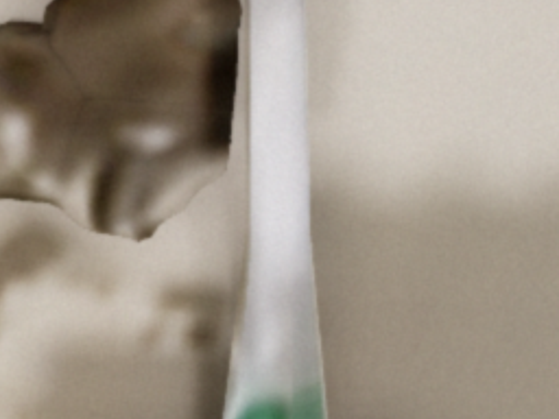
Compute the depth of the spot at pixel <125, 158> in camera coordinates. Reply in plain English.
Depth: 181 mm.
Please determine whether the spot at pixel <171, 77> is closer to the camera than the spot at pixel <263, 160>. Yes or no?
No
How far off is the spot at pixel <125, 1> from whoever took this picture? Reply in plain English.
Its depth is about 173 mm.
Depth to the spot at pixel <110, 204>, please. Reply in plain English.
Estimated at 184 mm.
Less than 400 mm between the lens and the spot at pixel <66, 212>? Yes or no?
Yes
